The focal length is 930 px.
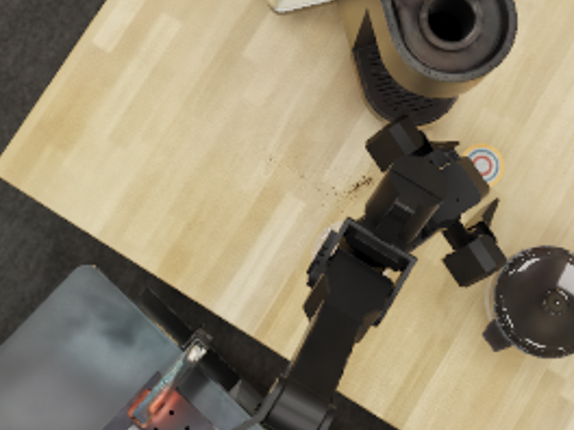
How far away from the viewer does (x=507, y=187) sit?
1.105m

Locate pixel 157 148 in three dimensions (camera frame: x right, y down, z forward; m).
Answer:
(-0.153, -0.079, 1.101)

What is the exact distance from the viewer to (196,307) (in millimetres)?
1790

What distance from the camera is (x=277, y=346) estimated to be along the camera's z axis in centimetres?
108.7

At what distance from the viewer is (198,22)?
1.112m

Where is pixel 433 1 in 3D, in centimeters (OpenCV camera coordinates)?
(13.4, -19.7, 84.3)

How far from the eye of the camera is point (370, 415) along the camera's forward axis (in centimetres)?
178.1

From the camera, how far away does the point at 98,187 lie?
109.6 cm

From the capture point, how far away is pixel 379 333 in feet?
3.578

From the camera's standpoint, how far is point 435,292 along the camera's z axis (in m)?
1.095

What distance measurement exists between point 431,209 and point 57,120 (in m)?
0.493

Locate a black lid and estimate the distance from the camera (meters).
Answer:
(529, 294), 1.023 meters
